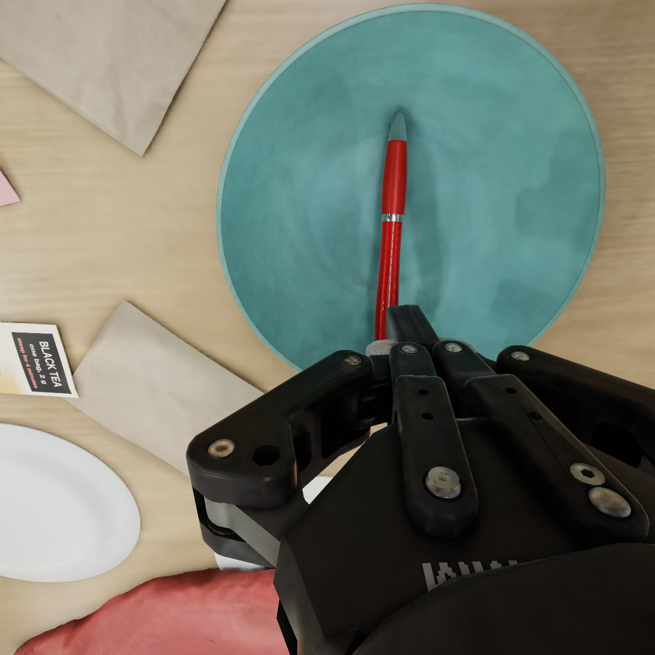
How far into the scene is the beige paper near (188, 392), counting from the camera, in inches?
Measured from the camera, the beige paper near (188, 392) is 11.6 in away.
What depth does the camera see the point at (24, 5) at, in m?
The point at (24, 5) sits 0.193 m from the camera.
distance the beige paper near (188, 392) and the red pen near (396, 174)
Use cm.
The direct distance between the beige paper near (188, 392) and the red pen near (396, 174) works out to 20.3 cm.
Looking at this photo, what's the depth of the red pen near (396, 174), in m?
The camera is separated from the red pen near (396, 174) by 0.212 m.
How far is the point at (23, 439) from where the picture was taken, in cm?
Looking through the camera, the point at (23, 439) is about 30.9 cm away.
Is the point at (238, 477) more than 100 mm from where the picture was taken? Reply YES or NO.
NO
